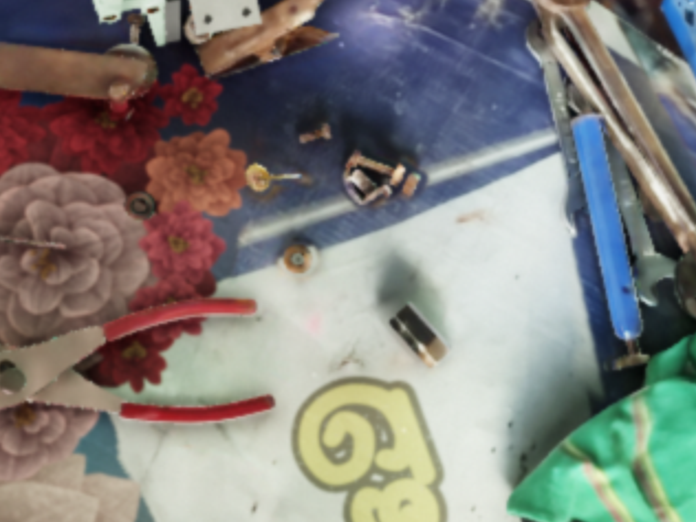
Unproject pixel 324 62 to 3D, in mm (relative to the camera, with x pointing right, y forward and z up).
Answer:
(-12, 593, 104)

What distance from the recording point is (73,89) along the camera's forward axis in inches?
21.78

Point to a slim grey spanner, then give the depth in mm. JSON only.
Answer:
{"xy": [558, 102], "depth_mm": 601}

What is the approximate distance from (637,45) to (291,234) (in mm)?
223

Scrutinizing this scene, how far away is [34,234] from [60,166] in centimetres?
3.6

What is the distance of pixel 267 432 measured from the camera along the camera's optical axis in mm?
545

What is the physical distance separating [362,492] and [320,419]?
1.57 inches

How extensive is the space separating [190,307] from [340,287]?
0.07 m

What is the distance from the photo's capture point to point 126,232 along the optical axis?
55.8 centimetres

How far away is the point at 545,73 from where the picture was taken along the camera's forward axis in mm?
604

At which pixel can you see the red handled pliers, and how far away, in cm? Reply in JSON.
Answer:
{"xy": [38, 366], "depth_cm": 52.8}

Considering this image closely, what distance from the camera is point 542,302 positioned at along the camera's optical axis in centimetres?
57.9

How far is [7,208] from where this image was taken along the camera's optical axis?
1.813 ft

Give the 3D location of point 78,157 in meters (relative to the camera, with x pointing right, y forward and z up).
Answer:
(-0.132, 0.563, 0.051)

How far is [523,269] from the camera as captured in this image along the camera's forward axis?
58.2 centimetres

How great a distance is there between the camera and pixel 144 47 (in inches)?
22.88

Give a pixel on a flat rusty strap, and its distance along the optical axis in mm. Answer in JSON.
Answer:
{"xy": [131, 64], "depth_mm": 556}
